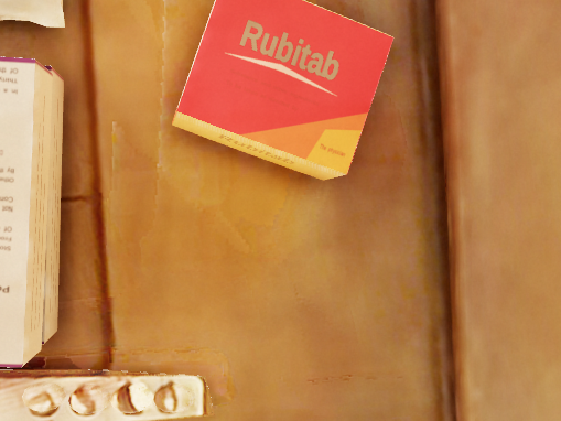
what is distance of the surface at column 194, row 351 to the camera
A. 3.6cm
B. 7.3cm
C. 29.1cm
D. 14.6cm
Answer: C.
How far away does the small red medicine box at column 261, row 90 sit from the point where this was shot?
A. 76.3cm
B. 26.1cm
C. 44.6cm
Answer: B.
Quick one: depth of the surface at column 49, row 270?
A. 16.9cm
B. 26.2cm
Answer: B.
At what distance from the camera does the surface at column 251, row 68 appear?
A. 56.9cm
B. 124.2cm
C. 11.9cm
D. 26.0cm
Answer: D.
For the surface at column 411, row 401 and the surface at column 505, row 311, which is farther from the camera?
A. the surface at column 505, row 311
B. the surface at column 411, row 401
Answer: B.
what is distance between the small red medicine box at column 261, row 90 and the surface at column 411, row 401
A. 27.5cm
B. 14.1cm
C. 7.2cm
Answer: B.
